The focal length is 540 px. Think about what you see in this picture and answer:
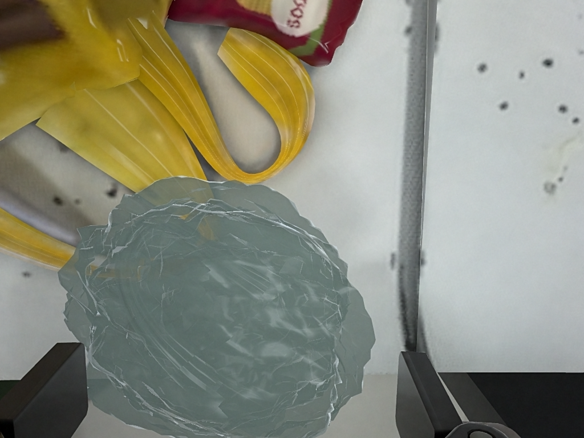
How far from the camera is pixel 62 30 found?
0.196 m

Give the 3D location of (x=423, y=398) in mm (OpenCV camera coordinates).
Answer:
(30, 40, 122)

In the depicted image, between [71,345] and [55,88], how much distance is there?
113mm

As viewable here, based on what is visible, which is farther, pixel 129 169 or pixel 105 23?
pixel 129 169

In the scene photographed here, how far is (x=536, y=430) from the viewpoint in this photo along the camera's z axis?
0.608 metres

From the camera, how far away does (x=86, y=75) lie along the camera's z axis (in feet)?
0.689

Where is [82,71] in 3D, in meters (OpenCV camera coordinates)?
(-0.081, -0.057, 0.209)

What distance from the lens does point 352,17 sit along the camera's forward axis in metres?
0.214

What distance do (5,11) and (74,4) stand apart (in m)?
0.027

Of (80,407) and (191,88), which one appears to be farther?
(191,88)

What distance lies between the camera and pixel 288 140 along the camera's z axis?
23.6cm

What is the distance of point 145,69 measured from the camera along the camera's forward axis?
211 millimetres

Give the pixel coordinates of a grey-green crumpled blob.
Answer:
(291,339)

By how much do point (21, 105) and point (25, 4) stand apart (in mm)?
38

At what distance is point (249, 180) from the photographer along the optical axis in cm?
23.9

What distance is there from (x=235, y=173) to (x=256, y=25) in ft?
0.201

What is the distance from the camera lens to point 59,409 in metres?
0.133

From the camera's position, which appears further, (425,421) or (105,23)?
(105,23)
